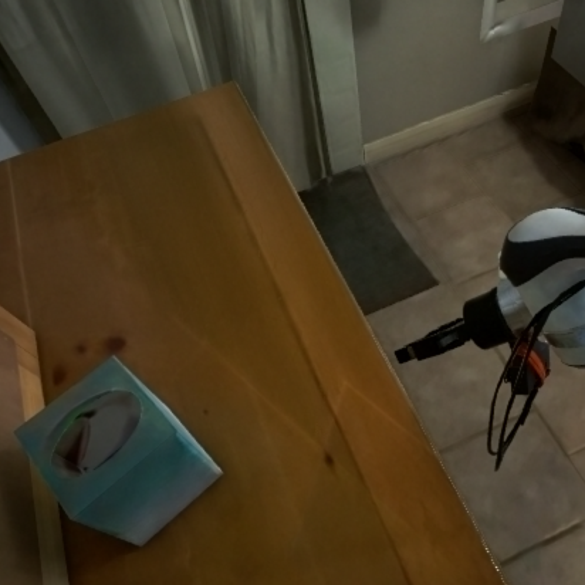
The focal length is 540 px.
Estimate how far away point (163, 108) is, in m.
0.923
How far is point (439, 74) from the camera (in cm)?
196.7
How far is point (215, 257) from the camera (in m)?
0.743
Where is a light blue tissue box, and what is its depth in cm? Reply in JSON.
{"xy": [102, 460], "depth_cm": 60.3}
